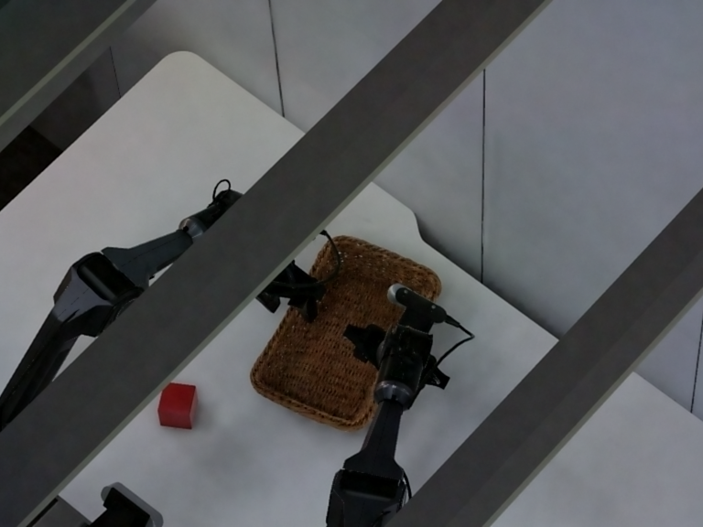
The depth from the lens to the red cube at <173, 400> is four hundred thirty centimetres.
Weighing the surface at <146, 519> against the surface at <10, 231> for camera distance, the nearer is the surface at <146, 519>.
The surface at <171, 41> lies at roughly four hundred seventy centimetres from the camera.
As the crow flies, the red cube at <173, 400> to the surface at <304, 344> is twenty-two centimetres.
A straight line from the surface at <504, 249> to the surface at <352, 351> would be twenty-seven centimetres long.
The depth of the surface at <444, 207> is four hundred forty-one centimetres.
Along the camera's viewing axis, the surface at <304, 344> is four hundred thirty-seven centimetres out.
